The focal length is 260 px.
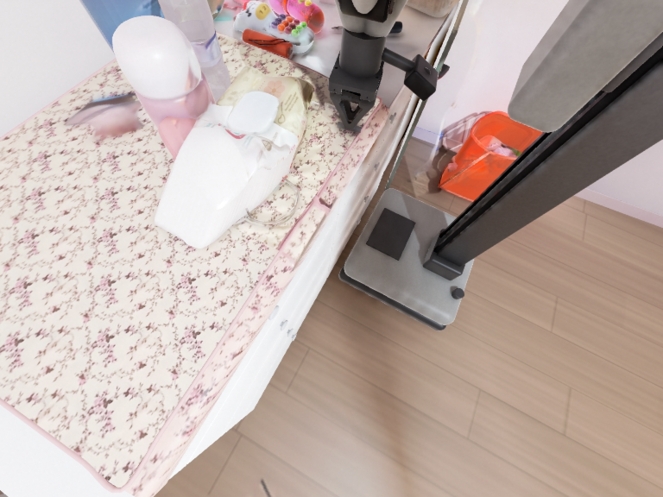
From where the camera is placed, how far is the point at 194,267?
1.169 ft

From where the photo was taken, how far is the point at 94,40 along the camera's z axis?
48.8 cm

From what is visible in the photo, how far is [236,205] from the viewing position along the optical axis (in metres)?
0.363

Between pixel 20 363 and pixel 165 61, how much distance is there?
0.385 metres

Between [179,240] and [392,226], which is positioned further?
[392,226]

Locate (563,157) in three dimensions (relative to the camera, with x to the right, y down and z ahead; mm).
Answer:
(440, -173, 501)

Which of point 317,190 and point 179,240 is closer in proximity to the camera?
point 179,240

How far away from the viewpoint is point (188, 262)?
358 mm

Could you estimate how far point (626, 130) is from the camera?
0.424m

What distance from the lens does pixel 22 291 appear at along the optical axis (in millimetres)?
330

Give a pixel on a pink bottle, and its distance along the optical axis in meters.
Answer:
[179, 123], 0.366 meters

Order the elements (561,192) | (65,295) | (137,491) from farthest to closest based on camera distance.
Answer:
(561,192) > (65,295) > (137,491)

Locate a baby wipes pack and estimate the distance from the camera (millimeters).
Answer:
(264, 96), 410 millimeters

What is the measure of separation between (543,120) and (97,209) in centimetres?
70.7

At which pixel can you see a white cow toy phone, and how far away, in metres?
(255, 17), 0.549 metres

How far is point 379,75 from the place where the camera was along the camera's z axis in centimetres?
35.8

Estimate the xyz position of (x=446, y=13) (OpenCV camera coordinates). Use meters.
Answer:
(0.286, -0.583, 0.653)

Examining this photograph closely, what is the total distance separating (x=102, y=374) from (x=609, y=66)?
74.0 cm

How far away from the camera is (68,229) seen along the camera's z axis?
366 mm

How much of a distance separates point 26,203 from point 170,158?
0.200 m
